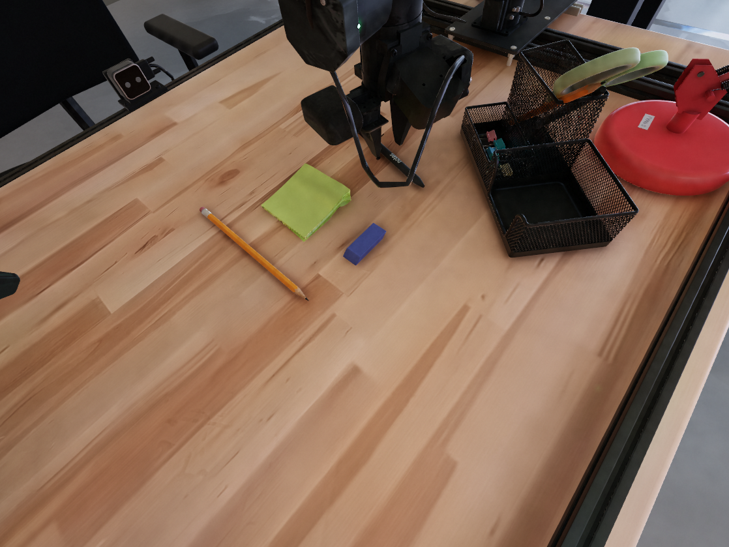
Roughly how much farther back than the orange pencil @ [282, 278] is the spot at pixel [726, 391]?
[a] 141.7 cm
[b] 69.6 cm
b
Roughly how much farther back than the black mesh organizer @ [545, 200] is the spot at pixel [156, 20]?
[a] 46.5 cm
[b] 21.3 cm
a
Roughly how much farther back than the spot at pixel [401, 510] is the spot at pixel [692, 166]?
[a] 38.4 cm
[b] 20.7 cm
[c] 11.2 cm
c
Roughly how much farther back than the spot at pixel [312, 487] is the red desk lamp @ [668, 162]?
[a] 10.7 cm
[b] 5.4 cm
[c] 7.6 cm
[d] 15.0 cm
a
From where this photo was taken, how far away is the spot at pixel [321, 197]?
[a] 10.0 cm
[b] 5.0 cm
[c] 20.2 cm
[d] 40.6 cm
d
Distance of the spot at pixel [110, 532] from camera < 10 cm?
[a] No
[b] Yes
a
From the spot at pixel [110, 532], how far is the orange pencil @ [282, 278]?
[a] 12.1 cm
[b] 90.0 cm
[c] 46.1 cm
[d] 23.6 cm
d
Length of the straight line joining the black mesh organizer @ [545, 200] and the red desk lamp @ [668, 162]?
[a] 12.9 cm
[b] 19.2 cm
a
